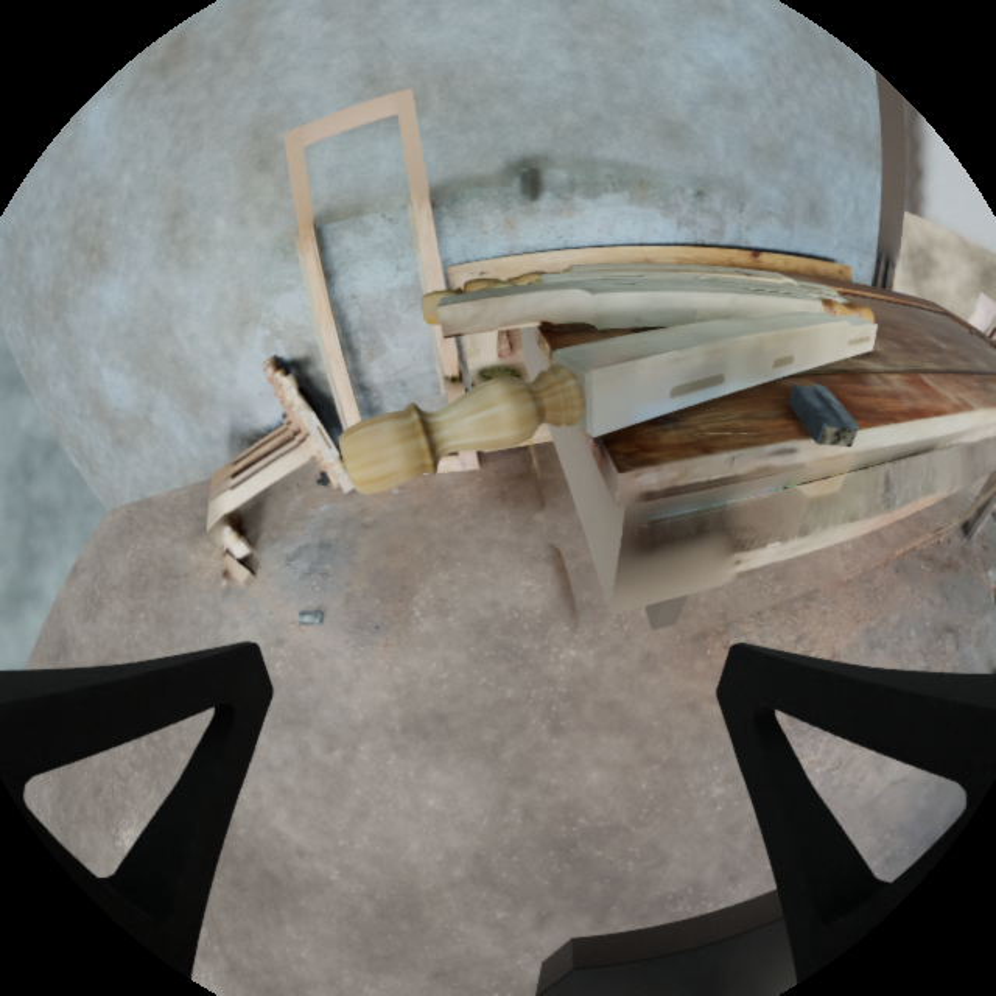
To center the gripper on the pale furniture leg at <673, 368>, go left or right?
right
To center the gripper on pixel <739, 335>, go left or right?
right
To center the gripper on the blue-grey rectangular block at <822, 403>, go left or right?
right
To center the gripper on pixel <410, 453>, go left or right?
left
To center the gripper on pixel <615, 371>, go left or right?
right
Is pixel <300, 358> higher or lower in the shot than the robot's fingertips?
higher
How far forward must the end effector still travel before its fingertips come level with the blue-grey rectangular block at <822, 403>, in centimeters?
about 26.6cm
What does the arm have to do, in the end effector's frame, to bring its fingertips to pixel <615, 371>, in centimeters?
10.1cm right, 8.7cm up, 27.0cm forward
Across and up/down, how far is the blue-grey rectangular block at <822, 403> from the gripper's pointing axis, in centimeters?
34.7cm right, 8.0cm up
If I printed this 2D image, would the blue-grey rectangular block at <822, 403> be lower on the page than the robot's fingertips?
no
